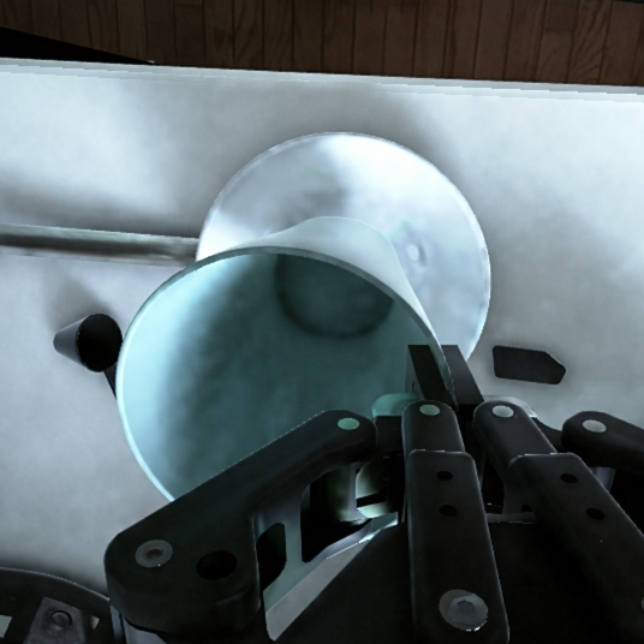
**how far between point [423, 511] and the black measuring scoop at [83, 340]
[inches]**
11.5 in

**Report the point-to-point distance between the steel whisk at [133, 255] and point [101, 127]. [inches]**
2.6 in

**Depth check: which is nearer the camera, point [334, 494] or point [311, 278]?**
point [334, 494]

